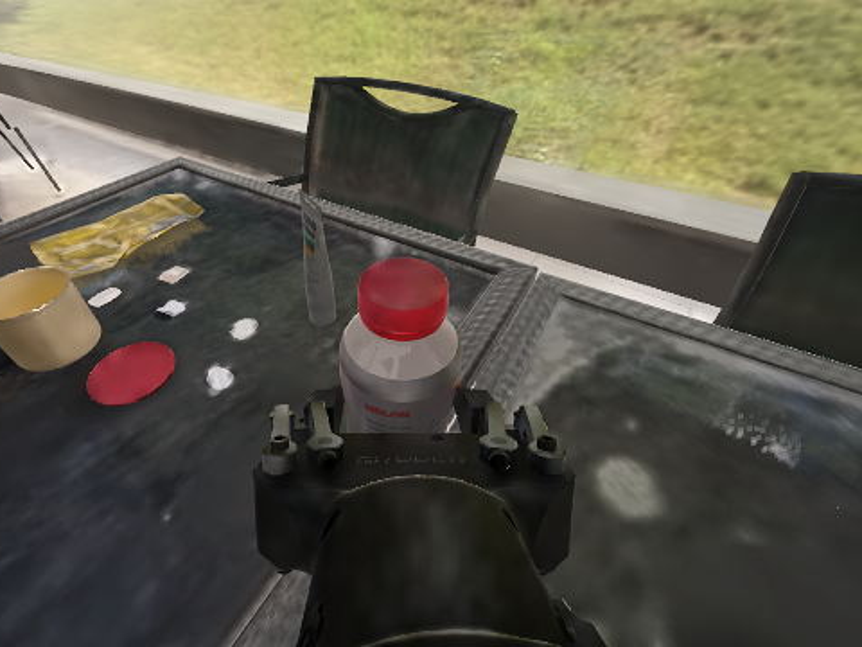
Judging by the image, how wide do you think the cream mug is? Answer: The span of the cream mug from edge to edge is 12.1 centimetres.
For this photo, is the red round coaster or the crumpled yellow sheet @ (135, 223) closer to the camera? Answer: The red round coaster and the crumpled yellow sheet differ in depth, and the closer of them is the red round coaster.
